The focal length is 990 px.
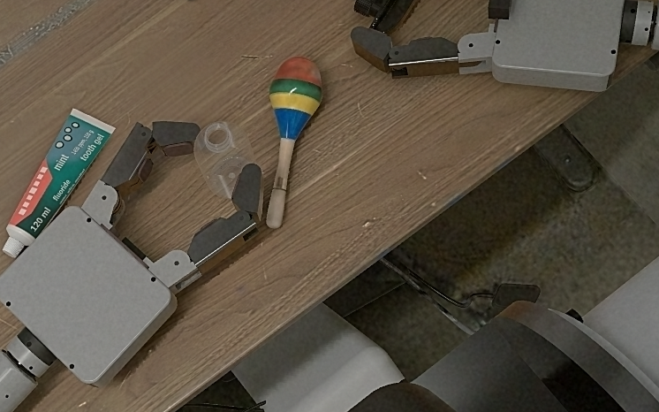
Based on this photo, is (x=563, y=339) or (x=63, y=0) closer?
(x=563, y=339)

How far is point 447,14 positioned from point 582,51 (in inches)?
6.93

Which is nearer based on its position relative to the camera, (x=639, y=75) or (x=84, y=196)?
(x=84, y=196)

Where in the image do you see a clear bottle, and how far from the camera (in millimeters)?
[218, 138], 1088 millimeters

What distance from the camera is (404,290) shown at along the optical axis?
197.6 cm

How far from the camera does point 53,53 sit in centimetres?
117.9

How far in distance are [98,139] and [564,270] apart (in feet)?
3.716

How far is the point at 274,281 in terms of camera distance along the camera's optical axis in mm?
1090

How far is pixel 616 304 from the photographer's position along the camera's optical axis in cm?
56.5

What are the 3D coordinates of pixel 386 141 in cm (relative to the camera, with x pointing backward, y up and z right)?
(-113.8, 7.4, 6.4)

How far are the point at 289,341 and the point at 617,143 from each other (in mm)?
757

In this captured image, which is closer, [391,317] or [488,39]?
[488,39]

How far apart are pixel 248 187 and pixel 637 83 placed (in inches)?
37.72

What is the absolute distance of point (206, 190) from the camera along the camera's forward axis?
1123 millimetres

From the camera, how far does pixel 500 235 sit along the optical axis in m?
2.007

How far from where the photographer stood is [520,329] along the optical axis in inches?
21.63

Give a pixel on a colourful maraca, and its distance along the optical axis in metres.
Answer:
(298, 76), 1.100 metres

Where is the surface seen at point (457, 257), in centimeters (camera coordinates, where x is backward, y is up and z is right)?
(-199.5, -10.2, 25.0)

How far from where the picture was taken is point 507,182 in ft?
6.695
